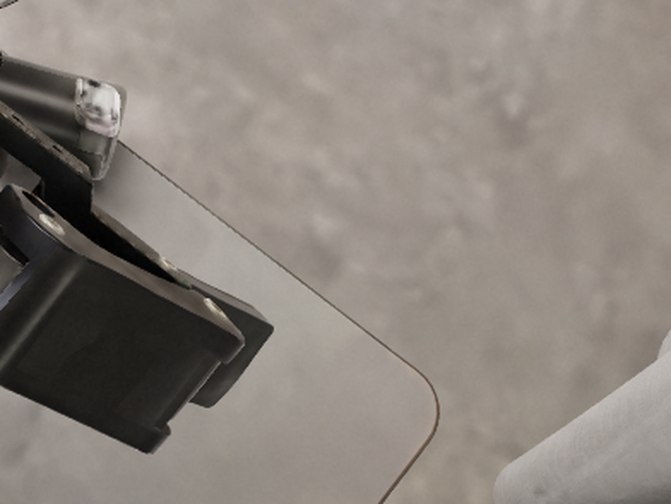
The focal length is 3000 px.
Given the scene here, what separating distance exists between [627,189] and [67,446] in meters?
0.948

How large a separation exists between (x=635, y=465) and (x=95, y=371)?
1193 millimetres

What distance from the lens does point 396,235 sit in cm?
209.9

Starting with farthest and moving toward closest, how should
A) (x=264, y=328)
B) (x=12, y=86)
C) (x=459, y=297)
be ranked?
(x=459, y=297) → (x=12, y=86) → (x=264, y=328)

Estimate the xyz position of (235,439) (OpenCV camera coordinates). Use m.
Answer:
(-0.042, 0.078, 1.246)

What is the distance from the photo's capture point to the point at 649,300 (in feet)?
6.899

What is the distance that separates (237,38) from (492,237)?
0.229 metres

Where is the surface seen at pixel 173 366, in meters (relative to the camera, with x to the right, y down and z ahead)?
(-0.028, 0.020, 0.521)

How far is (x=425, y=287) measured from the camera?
2.092 meters

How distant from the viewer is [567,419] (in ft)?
6.813

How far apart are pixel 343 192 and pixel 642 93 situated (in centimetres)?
22.8

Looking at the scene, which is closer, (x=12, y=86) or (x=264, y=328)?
(x=264, y=328)

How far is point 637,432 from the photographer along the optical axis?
5.380 ft

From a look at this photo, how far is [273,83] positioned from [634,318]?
0.303 meters

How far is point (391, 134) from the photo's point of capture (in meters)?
2.117

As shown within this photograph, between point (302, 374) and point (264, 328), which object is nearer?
point (264, 328)

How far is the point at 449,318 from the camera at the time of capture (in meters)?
2.088

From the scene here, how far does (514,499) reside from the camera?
195.5 centimetres

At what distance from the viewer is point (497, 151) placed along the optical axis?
2.121 metres

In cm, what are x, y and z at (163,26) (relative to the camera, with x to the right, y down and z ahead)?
(-12.1, -15.9, 212.3)

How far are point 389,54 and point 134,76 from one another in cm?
18.1

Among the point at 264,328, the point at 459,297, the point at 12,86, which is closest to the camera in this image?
the point at 264,328
